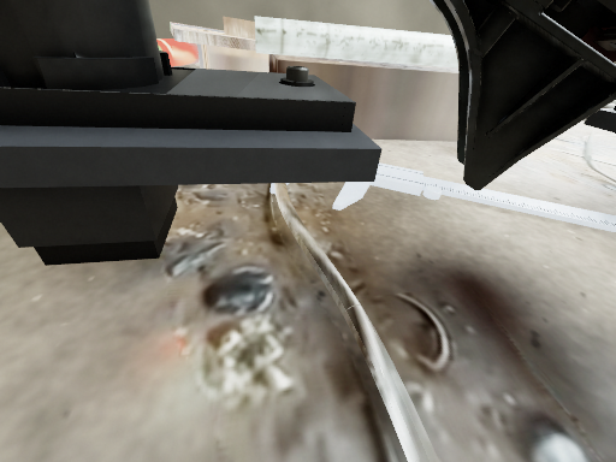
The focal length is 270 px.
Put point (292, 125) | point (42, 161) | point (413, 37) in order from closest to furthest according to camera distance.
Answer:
1. point (42, 161)
2. point (292, 125)
3. point (413, 37)

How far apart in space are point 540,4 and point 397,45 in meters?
0.230

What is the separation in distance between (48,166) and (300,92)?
8.5 centimetres

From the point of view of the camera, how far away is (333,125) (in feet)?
0.338

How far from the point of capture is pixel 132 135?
8.6 centimetres

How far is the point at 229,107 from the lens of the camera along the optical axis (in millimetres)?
93

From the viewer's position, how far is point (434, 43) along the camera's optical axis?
319 mm

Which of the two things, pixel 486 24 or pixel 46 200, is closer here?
pixel 46 200

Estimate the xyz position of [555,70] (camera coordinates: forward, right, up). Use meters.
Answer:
(0.134, 0.121, 0.078)

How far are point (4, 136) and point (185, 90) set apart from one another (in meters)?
0.052

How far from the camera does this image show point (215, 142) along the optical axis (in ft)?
0.281

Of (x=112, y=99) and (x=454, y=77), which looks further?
(x=454, y=77)

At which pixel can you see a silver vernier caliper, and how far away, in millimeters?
(351,189), 193 millimeters

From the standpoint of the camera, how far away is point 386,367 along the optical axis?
86 mm

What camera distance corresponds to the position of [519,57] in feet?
0.455

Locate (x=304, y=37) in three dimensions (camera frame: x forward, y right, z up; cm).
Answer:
(29.5, -0.3, 20.7)

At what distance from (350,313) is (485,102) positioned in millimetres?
142

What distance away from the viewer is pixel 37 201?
0.339 feet
